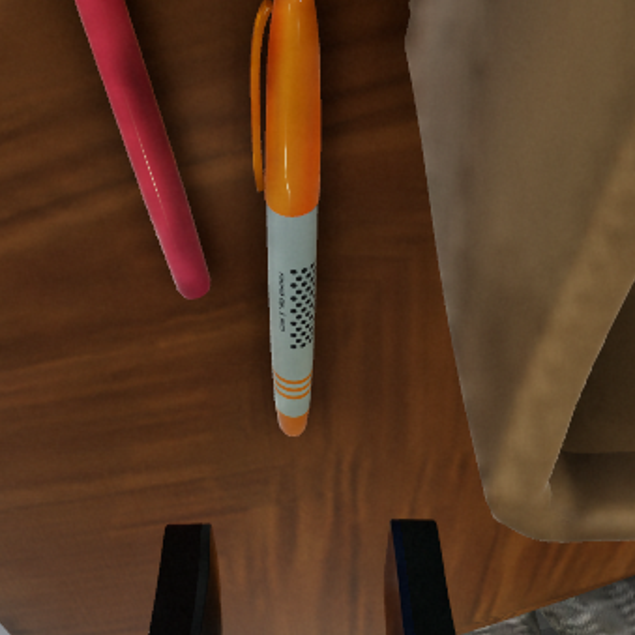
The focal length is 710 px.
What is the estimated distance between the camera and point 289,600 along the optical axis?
0.325 meters

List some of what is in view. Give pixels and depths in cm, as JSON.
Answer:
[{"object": "pink marker", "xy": [150, 143], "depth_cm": 14.9}]

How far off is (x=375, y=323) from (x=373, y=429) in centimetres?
5.0

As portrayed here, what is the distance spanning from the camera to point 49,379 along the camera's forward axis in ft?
0.721

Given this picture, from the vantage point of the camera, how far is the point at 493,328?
2.52 inches

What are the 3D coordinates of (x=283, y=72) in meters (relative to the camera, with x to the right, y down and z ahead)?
(-0.007, -0.049, 0.134)

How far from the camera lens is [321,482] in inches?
10.26

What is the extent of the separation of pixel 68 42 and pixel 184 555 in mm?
103

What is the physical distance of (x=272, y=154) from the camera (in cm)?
14.9

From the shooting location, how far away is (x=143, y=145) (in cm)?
14.8

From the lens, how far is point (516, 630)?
130.7 cm

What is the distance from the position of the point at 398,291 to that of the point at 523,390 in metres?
0.137

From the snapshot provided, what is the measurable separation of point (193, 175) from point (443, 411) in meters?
0.114

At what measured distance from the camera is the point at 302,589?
0.318 m

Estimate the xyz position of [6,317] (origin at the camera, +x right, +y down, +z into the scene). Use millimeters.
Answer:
(-88, -1, 200)
